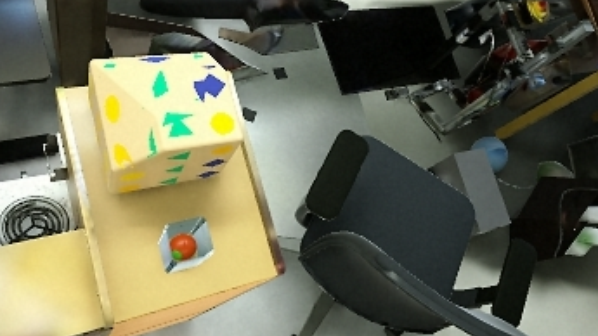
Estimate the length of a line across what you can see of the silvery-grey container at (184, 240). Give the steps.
True span: about 7.1 cm
Edges: (179, 222), (191, 266)
Span in the image = sqrt((191 - 179)^2 + (266 - 222)^2) = 46 px
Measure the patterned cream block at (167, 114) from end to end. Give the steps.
True span: about 20.5 cm
Edges: (95, 128), (233, 103)
Span in the image = sqrt((233 - 95)^2 + (128 - 103)^2) = 140 px
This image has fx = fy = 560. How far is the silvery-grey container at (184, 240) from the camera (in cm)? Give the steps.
Distance from the camera = focal length * true span / span in the image = 560 * 7.1 / 46 = 86.4 cm
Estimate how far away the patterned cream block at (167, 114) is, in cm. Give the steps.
Distance from the camera = focal length * true span / span in the image = 560 * 20.5 / 140 = 82.0 cm
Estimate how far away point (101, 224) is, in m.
0.868
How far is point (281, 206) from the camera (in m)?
2.073
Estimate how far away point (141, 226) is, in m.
0.892
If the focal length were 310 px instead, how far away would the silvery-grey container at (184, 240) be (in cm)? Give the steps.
Distance from the camera = focal length * true span / span in the image = 310 * 7.1 / 46 = 47.8 cm
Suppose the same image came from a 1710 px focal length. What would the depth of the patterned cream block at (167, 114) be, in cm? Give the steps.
Distance from the camera = focal length * true span / span in the image = 1710 * 20.5 / 140 = 250.4 cm
